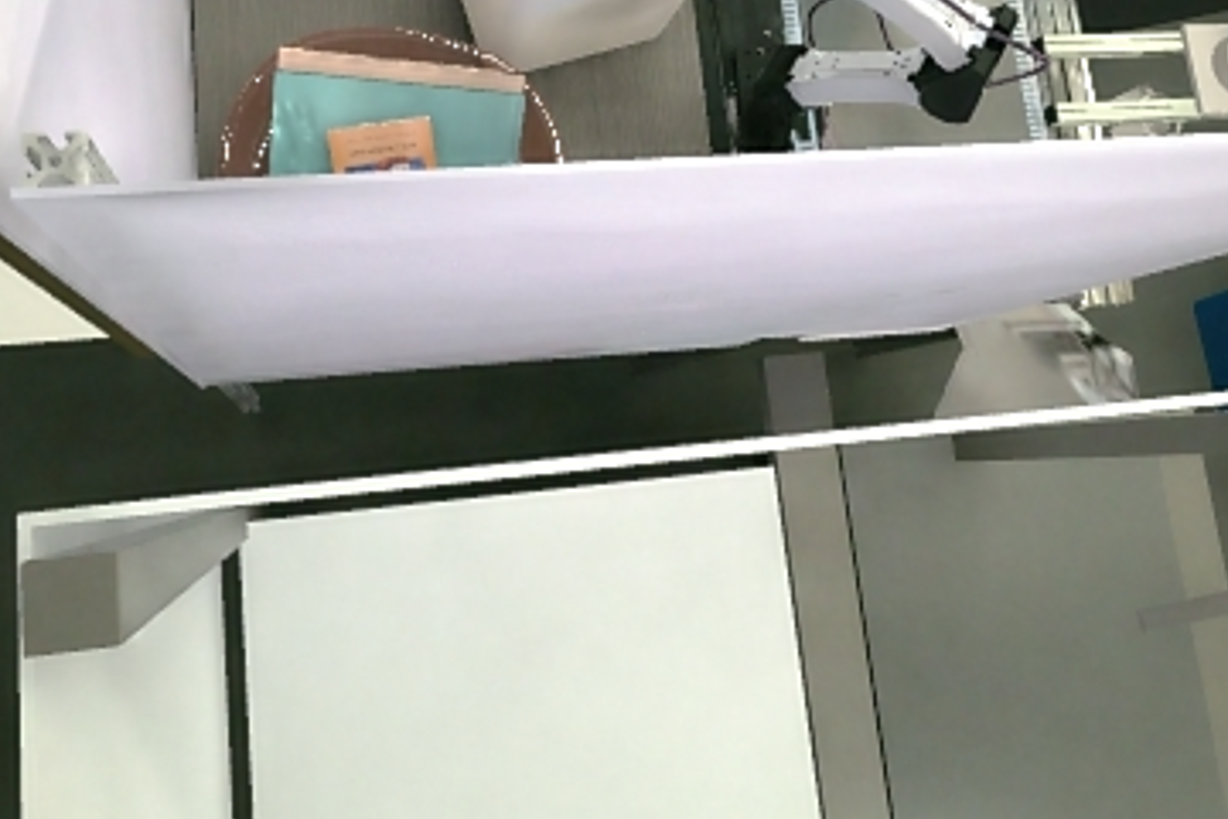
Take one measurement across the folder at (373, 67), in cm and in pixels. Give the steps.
Actual span ~ 30.4 cm
Opposite edges: (280, 58), (524, 82)
Apparent span = sqrt((524 - 280)**2 + (82 - 58)**2) = 245 px
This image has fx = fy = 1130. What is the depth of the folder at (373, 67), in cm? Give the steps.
Distance from the camera = focal length * actual span / apparent span = 1130 * 30.4 / 245 = 140.2 cm
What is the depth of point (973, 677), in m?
1.539
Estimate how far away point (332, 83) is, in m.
1.386
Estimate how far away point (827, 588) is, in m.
1.526
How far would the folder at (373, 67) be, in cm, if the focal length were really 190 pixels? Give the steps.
Distance from the camera = focal length * actual span / apparent span = 190 * 30.4 / 245 = 23.6 cm
